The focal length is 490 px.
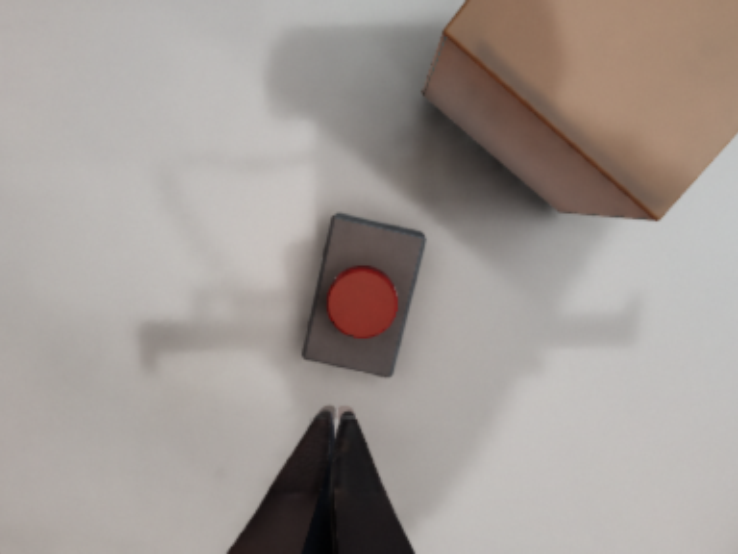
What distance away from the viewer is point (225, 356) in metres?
0.19

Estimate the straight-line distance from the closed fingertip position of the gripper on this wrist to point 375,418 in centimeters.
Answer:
8.9

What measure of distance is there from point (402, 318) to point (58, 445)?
0.479 feet

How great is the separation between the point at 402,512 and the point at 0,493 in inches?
6.37

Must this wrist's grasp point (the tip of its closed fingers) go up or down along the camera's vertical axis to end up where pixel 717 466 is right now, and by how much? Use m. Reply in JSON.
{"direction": "down", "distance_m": 0.042}

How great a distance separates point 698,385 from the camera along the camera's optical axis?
0.19 meters

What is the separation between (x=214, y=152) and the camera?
176 millimetres

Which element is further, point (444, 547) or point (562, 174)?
point (444, 547)

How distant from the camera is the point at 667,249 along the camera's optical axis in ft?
0.58

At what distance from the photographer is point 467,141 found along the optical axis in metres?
0.17

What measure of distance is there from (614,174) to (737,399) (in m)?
0.14

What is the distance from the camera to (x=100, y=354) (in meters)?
0.19

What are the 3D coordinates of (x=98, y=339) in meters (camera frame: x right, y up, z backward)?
(-0.102, -0.024, -0.189)

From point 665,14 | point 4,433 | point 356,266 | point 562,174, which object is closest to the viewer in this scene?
point 665,14

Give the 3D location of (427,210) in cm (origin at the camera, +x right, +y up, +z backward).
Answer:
(2.1, 2.4, -17.8)

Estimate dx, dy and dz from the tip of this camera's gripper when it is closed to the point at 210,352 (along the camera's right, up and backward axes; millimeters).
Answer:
(-54, 4, -82)

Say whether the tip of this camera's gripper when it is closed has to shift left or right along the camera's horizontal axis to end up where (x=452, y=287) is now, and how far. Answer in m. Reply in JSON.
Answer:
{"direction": "right", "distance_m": 0.038}

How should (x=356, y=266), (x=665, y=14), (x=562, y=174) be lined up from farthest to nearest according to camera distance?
(x=356, y=266), (x=562, y=174), (x=665, y=14)

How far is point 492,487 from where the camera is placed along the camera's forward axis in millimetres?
196

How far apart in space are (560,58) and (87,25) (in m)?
0.16

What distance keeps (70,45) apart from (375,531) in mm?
185

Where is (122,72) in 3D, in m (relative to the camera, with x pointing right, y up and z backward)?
(-0.085, 0.071, -0.172)

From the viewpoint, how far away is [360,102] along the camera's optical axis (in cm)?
17.2

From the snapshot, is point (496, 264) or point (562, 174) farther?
point (496, 264)

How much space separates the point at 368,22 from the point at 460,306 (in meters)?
0.10

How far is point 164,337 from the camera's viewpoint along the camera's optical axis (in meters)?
0.19

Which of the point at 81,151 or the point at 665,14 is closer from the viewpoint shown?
the point at 665,14
